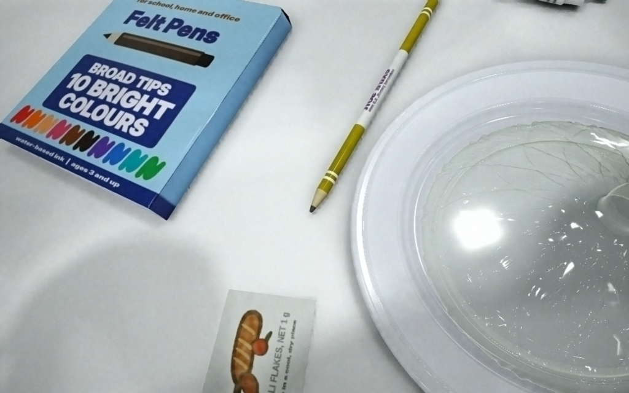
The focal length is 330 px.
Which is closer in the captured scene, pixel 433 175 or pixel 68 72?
pixel 433 175

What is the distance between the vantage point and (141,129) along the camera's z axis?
205mm

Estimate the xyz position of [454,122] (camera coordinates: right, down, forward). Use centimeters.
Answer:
(7.7, -4.0, 17.9)

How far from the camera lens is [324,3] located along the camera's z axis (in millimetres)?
248

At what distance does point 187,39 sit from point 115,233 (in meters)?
0.142

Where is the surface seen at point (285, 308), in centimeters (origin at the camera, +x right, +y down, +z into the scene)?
(-1.4, 5.6, 16.3)

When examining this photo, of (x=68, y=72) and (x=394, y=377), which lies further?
(x=68, y=72)

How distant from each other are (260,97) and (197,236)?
101 mm

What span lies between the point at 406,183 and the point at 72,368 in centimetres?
20.2

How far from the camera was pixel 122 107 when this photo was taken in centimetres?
21.6

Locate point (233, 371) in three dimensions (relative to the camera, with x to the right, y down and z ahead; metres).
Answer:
(-0.039, 0.083, 0.156)

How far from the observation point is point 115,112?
0.707 feet

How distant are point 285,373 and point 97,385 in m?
0.100

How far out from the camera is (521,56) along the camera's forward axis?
198 millimetres

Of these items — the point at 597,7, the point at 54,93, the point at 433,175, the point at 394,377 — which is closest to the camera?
the point at 394,377

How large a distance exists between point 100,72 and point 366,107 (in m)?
0.193

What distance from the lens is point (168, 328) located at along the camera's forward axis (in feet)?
0.566

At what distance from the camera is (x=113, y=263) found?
19.4 cm

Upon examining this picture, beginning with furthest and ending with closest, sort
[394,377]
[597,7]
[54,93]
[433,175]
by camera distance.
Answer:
[54,93]
[597,7]
[433,175]
[394,377]

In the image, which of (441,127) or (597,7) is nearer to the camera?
(441,127)

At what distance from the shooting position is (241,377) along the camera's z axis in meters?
0.154

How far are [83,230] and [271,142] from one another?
131 millimetres

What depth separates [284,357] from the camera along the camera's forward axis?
0.155m
